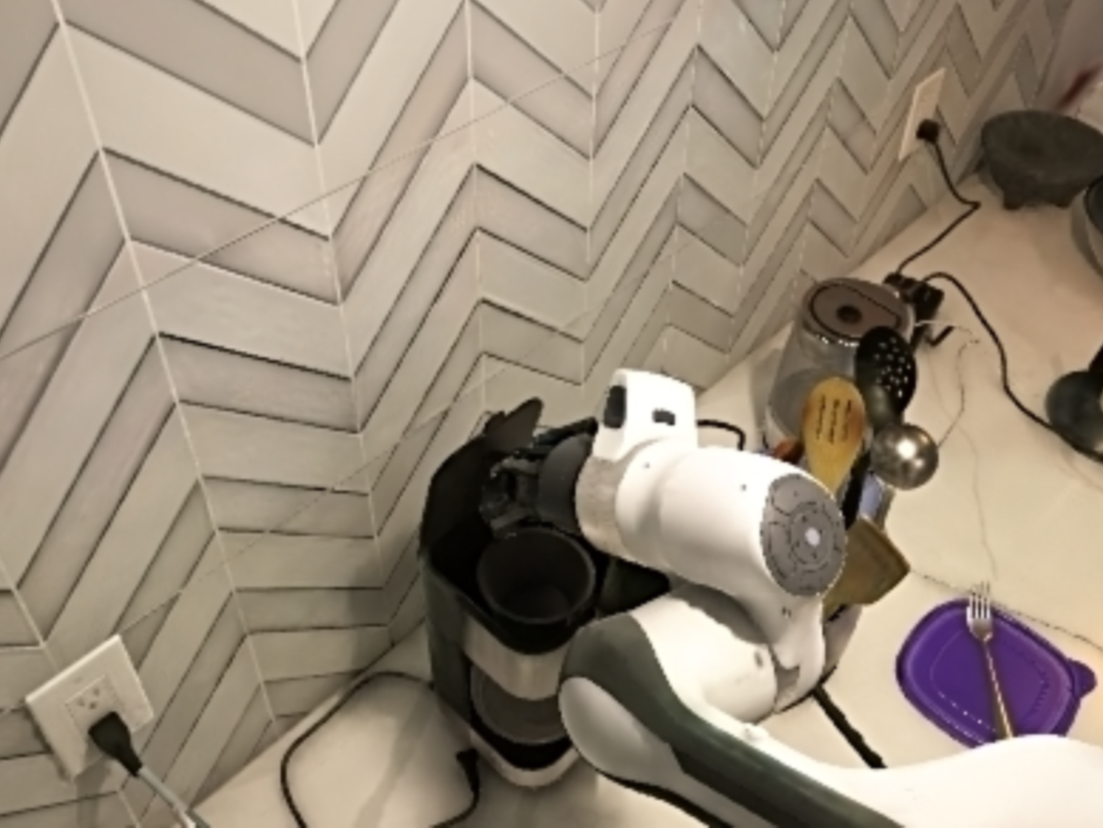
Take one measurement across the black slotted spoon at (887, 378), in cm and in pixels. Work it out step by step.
True size ~ 9.0 cm
Edges: (871, 329), (899, 413)
Apparent size = sqrt((899 - 871)**2 + (413 - 329)**2) = 89 px
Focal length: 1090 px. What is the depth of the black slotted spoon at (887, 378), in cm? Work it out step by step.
Depth = focal length * true size / apparent size = 1090 * 9.0 / 89 = 110.2 cm
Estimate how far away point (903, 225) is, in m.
1.758
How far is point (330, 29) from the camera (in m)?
0.736
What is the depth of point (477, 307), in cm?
101.1
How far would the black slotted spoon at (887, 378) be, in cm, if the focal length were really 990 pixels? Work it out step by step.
Depth = focal length * true size / apparent size = 990 * 9.0 / 89 = 100.1 cm
